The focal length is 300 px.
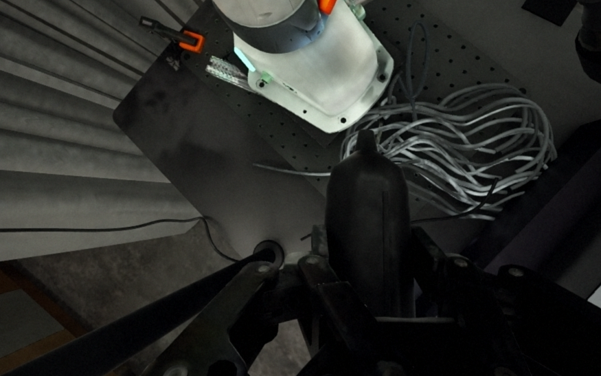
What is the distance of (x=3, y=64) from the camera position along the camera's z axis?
52.7cm

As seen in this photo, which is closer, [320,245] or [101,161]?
[320,245]

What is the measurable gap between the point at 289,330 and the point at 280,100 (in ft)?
3.937

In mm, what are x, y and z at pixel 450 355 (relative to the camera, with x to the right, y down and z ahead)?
(40, 44, 80)

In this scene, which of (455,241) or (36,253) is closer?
(455,241)

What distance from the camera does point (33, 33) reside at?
25.01 inches

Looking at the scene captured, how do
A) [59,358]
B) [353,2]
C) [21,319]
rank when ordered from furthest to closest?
1. [21,319]
2. [353,2]
3. [59,358]

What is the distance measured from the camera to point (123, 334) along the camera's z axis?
20.1 centimetres

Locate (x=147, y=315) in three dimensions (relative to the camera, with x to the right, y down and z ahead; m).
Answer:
(-0.108, 0.090, 0.225)

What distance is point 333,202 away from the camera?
0.511ft

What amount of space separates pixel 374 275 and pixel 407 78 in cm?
33.7

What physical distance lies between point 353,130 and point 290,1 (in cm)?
20.1

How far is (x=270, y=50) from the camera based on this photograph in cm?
33.4

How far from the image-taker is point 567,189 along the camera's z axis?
0.321 metres

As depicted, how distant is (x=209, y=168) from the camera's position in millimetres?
519

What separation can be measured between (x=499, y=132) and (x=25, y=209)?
0.925 meters

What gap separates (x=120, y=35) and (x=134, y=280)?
3.829ft

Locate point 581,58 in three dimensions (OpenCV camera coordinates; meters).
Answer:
(0.088, -0.041, 0.089)

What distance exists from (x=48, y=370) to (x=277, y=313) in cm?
12.9

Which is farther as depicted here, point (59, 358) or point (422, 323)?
point (59, 358)

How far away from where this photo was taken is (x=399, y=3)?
17.12 inches

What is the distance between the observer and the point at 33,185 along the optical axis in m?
0.709

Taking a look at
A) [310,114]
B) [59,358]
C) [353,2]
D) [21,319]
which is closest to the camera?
[59,358]
